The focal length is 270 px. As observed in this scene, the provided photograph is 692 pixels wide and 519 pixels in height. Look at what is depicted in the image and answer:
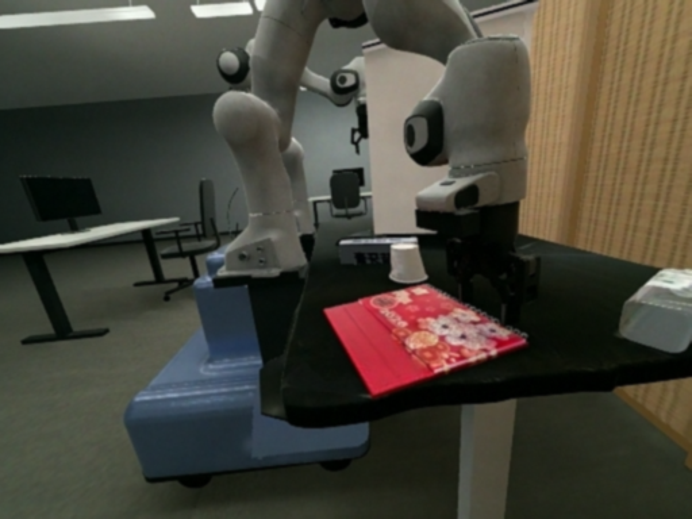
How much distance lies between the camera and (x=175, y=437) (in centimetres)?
78.1

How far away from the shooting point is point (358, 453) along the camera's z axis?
2.722 feet

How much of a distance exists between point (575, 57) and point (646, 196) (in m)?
0.669

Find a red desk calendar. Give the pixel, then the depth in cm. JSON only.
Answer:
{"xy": [383, 339], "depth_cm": 36.0}

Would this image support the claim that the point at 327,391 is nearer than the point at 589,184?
Yes

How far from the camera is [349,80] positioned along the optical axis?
3.271ft

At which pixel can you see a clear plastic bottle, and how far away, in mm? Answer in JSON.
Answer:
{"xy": [669, 304], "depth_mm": 292}

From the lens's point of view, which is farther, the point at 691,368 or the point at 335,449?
the point at 335,449

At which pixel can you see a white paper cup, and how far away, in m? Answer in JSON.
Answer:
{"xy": [411, 260], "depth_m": 0.552}

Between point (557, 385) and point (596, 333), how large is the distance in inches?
4.67

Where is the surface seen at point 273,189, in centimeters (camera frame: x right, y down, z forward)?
(-16.5, -15.9, 61.6)

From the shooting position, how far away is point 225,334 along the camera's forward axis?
0.903 m

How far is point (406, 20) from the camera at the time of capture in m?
0.407

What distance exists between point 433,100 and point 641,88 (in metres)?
1.119

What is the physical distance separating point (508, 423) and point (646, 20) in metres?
1.335

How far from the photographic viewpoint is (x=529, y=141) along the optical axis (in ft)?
4.424

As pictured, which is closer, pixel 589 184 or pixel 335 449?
pixel 335 449

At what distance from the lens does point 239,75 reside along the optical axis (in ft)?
3.097

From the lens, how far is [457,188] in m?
0.297

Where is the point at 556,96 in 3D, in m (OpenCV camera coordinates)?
(0.946, -0.733, 1.213)
